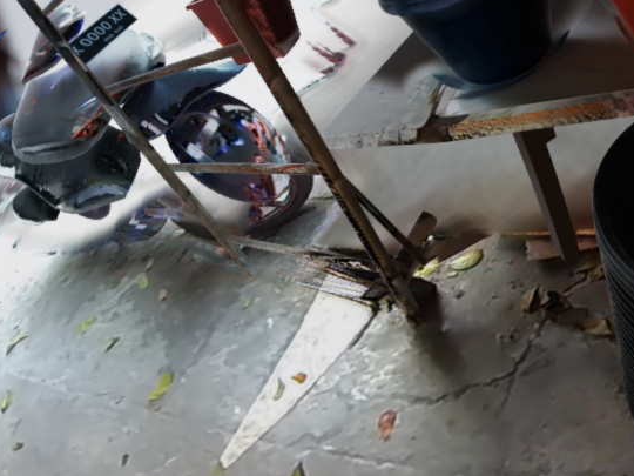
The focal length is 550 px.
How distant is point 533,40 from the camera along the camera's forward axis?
0.73m

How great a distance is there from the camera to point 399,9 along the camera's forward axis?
72.1 centimetres

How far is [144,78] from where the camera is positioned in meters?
1.09

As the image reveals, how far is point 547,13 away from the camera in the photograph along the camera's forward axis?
727 millimetres
